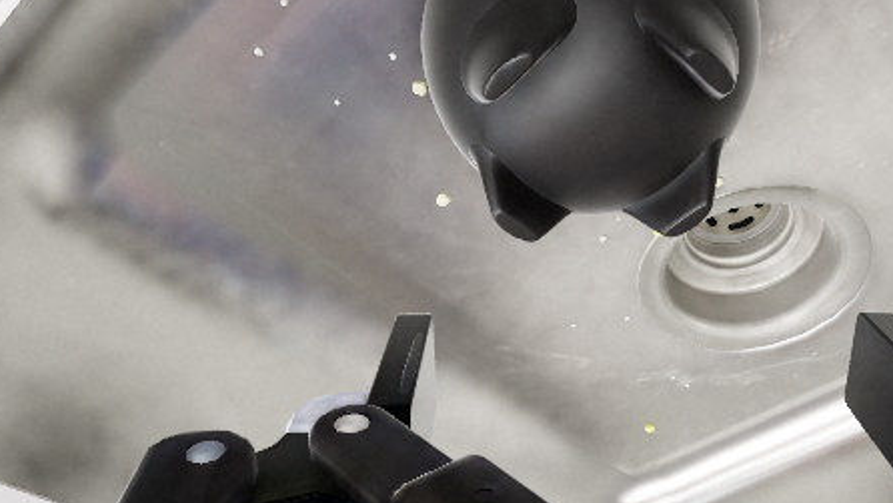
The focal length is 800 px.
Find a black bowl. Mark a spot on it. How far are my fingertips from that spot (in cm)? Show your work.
Where the fingertips would meet: pixel (634, 330), depth ≈ 17.4 cm
Black bowl: pixel (657, 9), depth ≈ 23.3 cm
Ahead = object depth − fingertip depth = 23.3 − 17.4 = 5.9 cm
Right of the fingertips ≈ 1.2 cm
Down from the fingertips ≈ -8.9 cm
Straight-line distance = √(ahead² + right² + down²) = √(5.9² + 1.2² + (-8.9)²) = 10.7 cm
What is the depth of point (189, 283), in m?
0.342
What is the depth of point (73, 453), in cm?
27.7
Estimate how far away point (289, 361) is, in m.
0.369
